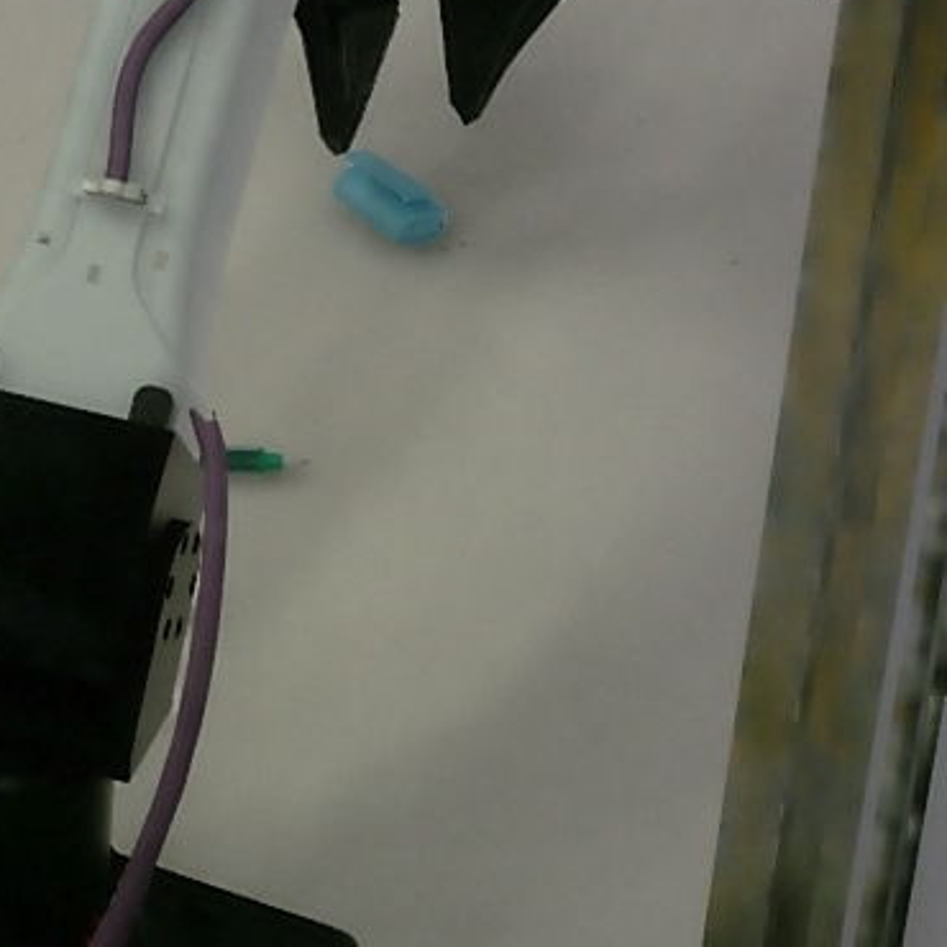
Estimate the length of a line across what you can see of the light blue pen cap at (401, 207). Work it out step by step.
Real size ≈ 4.5 cm
Edge pixels: (343, 169), (440, 234)
Size in pixels = √((440 - 343)² + (234 - 169)²) = 117 px
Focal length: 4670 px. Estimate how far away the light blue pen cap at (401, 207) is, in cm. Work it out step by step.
Distance = focal length × real size / size in pixels = 4670 × 4.5 / 117 = 179.6 cm
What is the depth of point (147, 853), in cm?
121.1
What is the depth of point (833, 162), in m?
0.76
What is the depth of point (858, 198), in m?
0.76
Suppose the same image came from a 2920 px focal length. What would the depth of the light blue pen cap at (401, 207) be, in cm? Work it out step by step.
Distance = focal length × real size / size in pixels = 2920 × 4.5 / 117 = 112.3 cm
